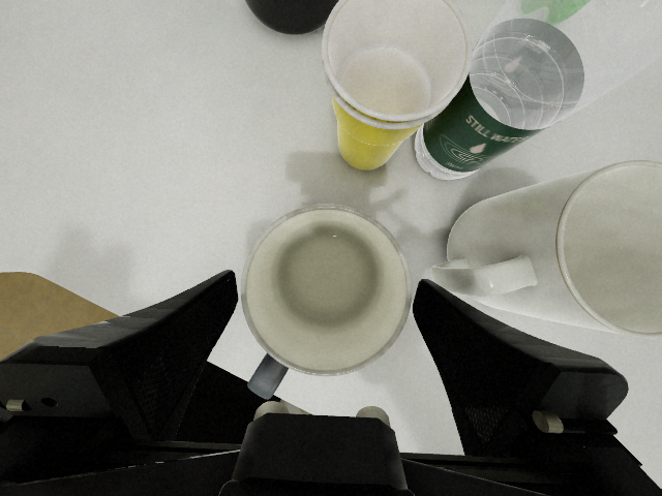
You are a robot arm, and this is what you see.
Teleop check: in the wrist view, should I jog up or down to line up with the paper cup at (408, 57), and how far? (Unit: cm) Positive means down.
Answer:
-12.6
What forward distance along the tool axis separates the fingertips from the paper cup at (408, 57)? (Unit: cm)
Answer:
7.0
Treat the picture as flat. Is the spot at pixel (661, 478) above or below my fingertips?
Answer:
below
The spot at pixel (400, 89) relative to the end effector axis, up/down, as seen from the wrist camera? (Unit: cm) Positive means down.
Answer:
-11.3
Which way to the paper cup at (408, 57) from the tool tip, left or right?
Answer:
right
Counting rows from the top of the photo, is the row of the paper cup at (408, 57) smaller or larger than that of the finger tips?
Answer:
smaller
